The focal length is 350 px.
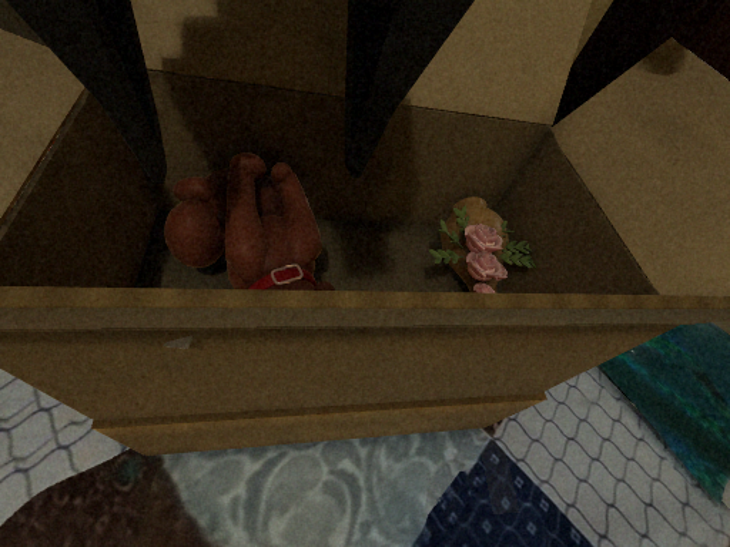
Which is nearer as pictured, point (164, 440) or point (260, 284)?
point (260, 284)

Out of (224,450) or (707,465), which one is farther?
(707,465)

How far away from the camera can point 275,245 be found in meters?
0.192

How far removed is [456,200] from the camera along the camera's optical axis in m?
0.279

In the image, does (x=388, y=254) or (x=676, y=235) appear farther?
(x=388, y=254)

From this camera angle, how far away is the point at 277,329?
0.375 feet

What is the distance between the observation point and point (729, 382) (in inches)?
14.43

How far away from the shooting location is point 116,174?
0.191 metres

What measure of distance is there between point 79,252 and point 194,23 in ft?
0.405

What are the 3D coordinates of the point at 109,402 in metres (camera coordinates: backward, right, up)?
(-0.155, -0.113, -0.057)

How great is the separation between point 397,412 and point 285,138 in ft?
0.599

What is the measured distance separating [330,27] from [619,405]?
0.409 meters

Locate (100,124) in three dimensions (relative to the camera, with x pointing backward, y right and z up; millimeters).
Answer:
(-174, -131, 74)

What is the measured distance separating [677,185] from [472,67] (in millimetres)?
123

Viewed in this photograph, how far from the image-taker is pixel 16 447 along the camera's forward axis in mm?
236

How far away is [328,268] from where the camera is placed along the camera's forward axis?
10.04 inches

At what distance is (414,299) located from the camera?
0.163 feet
